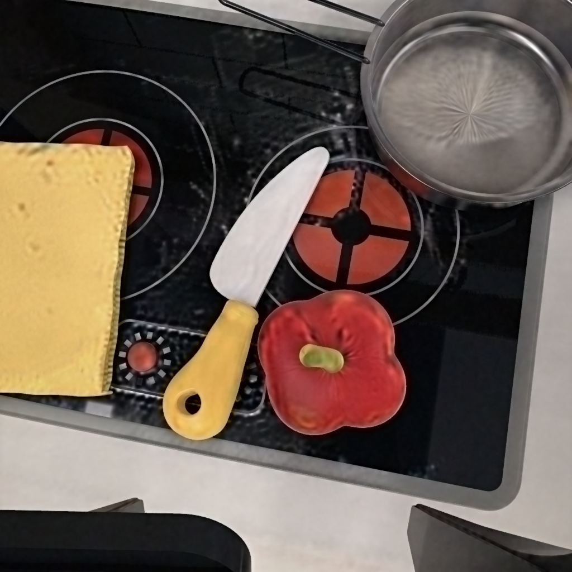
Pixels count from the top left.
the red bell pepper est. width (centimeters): 4.2
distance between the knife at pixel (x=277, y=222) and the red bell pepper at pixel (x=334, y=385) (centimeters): 8.5
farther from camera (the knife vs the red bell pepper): knife
